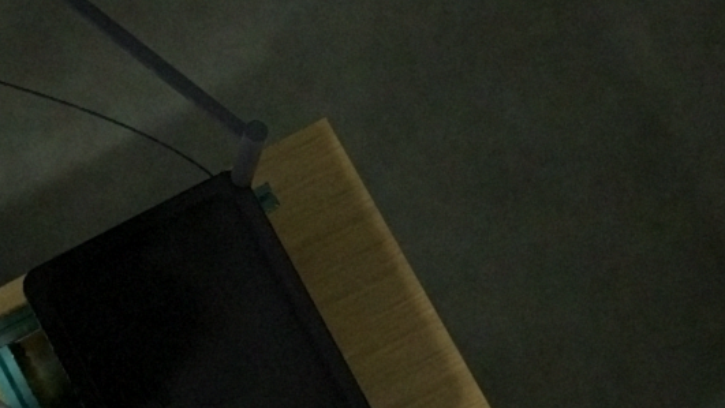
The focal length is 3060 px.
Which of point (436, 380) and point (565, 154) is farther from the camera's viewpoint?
point (565, 154)

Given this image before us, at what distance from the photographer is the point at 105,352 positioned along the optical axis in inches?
176.06

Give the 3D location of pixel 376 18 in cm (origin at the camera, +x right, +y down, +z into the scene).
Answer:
(2.5, -33.9, 560.0)

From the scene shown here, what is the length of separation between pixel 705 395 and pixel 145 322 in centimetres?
139.5

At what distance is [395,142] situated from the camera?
18.209ft

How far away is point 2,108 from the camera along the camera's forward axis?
5.480 metres

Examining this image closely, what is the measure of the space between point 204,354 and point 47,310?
23.8 centimetres

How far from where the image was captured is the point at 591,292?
217.66 inches

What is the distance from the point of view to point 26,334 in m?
4.609

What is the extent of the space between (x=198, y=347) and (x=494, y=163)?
1212mm

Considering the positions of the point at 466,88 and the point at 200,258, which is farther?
the point at 466,88

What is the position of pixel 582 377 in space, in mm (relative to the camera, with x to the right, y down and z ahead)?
(394, 310, 5491)

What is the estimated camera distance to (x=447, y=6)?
562.1 cm

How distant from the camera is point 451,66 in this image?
5595mm

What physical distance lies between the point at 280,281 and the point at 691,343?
1.248 m

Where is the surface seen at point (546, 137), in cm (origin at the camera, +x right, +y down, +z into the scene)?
(33.6, -12.2, 558.6)

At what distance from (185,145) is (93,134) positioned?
16.5cm

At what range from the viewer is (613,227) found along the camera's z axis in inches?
218.95

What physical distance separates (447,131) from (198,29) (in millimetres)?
488

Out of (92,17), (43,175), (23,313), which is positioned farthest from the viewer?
(43,175)

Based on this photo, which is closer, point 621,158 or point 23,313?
point 23,313

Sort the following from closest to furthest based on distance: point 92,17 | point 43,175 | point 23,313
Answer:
1. point 92,17
2. point 23,313
3. point 43,175

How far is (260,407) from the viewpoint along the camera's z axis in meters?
4.479
